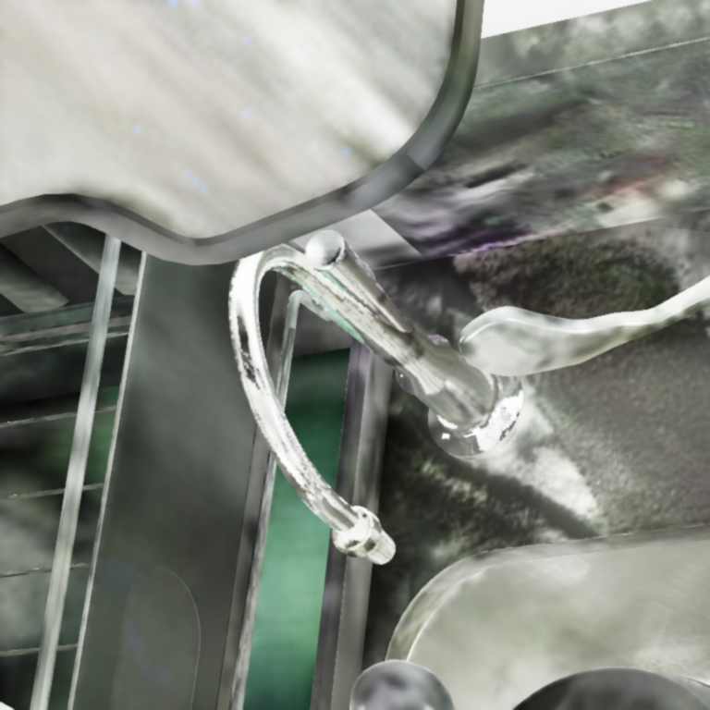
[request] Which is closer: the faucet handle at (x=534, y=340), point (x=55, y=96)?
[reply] Point (x=55, y=96)
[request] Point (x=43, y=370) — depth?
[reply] 41.9 in
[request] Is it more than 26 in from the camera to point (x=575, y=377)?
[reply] Yep
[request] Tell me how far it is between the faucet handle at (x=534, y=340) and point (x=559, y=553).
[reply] 4.2 in
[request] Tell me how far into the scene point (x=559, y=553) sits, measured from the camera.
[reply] 37.3 in
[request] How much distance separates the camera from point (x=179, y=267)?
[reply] 35.1 in
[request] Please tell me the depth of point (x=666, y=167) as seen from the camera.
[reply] 37.0 in
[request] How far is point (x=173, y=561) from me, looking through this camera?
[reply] 34.2 in
